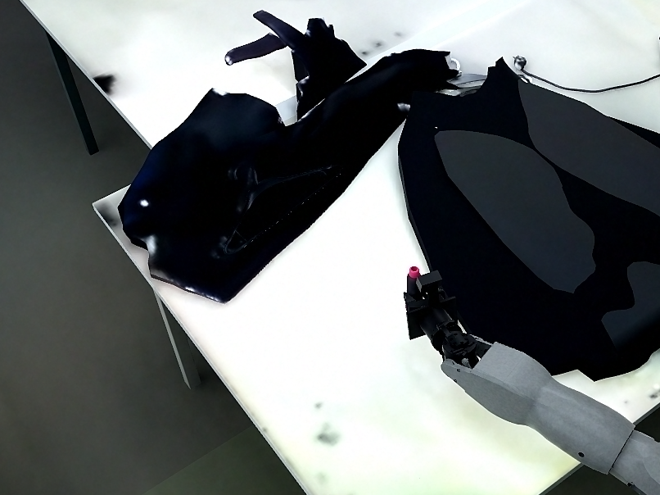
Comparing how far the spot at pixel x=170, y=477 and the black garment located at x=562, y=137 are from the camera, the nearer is the black garment located at x=562, y=137.
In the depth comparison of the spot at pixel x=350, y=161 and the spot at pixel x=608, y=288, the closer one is the spot at pixel x=608, y=288.
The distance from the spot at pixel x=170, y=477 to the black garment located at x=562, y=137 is 4.8 ft.
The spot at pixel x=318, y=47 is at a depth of 7.8 ft.
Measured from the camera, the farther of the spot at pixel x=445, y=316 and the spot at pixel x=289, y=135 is the spot at pixel x=289, y=135.
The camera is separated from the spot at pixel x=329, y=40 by 8.0 ft.
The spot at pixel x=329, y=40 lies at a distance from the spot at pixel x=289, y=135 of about 1.3 ft.
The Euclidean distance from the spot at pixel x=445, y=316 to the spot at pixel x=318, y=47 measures 3.4 ft.
